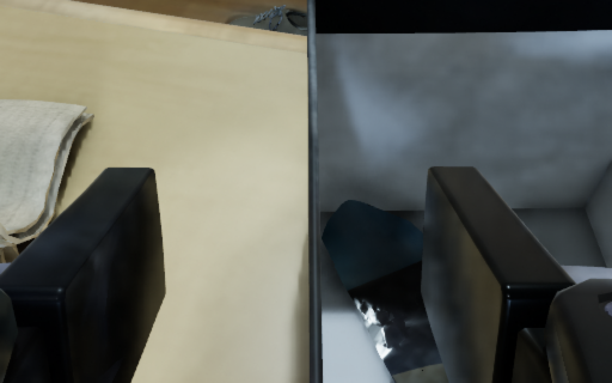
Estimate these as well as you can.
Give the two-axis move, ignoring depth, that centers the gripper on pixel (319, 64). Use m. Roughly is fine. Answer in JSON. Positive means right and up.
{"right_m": 0.01, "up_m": 0.01}
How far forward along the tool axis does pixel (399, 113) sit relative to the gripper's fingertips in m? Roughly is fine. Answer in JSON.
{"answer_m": 0.12}
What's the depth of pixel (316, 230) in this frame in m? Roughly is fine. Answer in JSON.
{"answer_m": 0.12}
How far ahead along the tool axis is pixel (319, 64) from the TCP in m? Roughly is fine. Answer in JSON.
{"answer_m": 0.11}
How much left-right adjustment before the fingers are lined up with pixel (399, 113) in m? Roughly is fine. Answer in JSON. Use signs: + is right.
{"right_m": 0.04}
